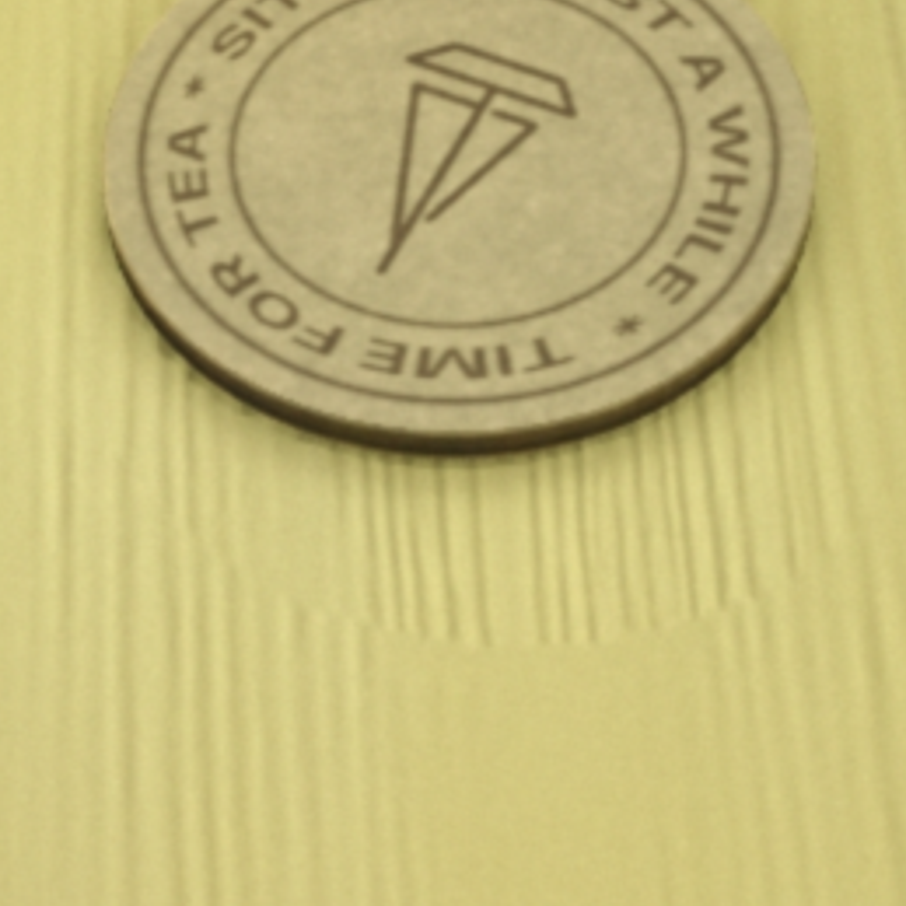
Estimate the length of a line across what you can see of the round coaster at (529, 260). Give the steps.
Actual size ≈ 9.7 cm
Edges: (102, 174), (815, 174)
Size in the image = 815 - 102 = 713 px
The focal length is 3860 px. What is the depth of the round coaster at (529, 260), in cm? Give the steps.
Distance = focal length × actual size / size in the image = 3860 × 9.7 / 713 = 52.5 cm
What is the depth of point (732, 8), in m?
0.543
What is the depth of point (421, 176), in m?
0.528
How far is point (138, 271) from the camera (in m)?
0.521
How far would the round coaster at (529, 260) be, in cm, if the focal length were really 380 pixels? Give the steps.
Distance = focal length × actual size / size in the image = 380 × 9.7 / 713 = 5.2 cm
